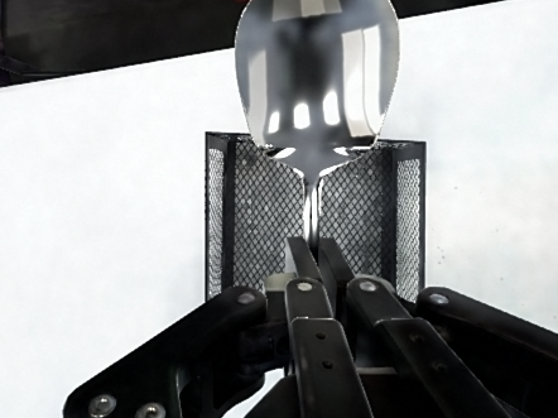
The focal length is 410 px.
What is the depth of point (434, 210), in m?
0.238
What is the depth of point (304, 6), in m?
0.161
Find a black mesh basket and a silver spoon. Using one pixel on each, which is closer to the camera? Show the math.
Black mesh basket: pixel (212, 143), depth ≈ 21.2 cm
Silver spoon: pixel (332, 11), depth ≈ 16.0 cm
Depths: 16.0 < 21.2
Closer to the camera: silver spoon
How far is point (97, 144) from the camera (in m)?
0.274
